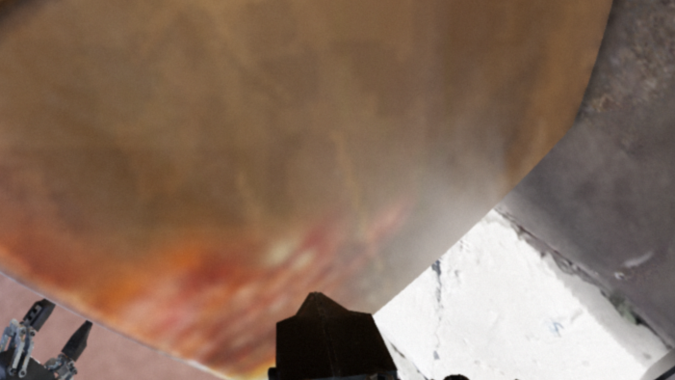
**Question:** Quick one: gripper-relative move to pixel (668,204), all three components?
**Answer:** 32.6cm right; 1.5cm up; 11.3cm forward.

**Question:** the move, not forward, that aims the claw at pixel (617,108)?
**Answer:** 26.8cm right; 9.1cm up.

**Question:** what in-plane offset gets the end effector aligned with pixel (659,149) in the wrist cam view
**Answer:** 29.7cm right; 6.1cm up.

